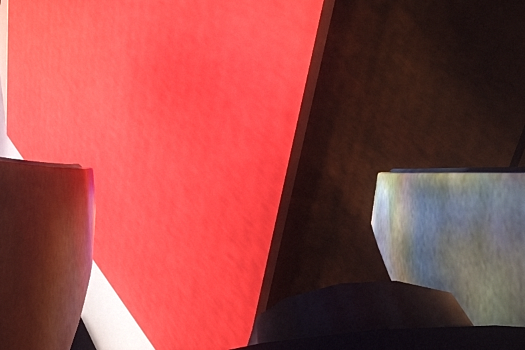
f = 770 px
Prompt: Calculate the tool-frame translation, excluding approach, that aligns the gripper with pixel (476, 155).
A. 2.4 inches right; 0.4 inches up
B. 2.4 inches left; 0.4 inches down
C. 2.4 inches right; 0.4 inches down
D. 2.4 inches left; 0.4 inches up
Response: C

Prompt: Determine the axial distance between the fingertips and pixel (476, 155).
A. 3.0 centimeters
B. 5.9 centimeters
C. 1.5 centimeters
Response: B

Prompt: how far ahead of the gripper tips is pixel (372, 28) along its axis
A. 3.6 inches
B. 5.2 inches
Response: A

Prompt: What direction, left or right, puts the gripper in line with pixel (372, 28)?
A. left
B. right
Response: B

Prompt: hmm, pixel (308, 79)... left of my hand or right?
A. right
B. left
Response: A

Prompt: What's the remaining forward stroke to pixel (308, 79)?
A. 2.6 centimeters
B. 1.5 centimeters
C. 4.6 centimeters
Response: B

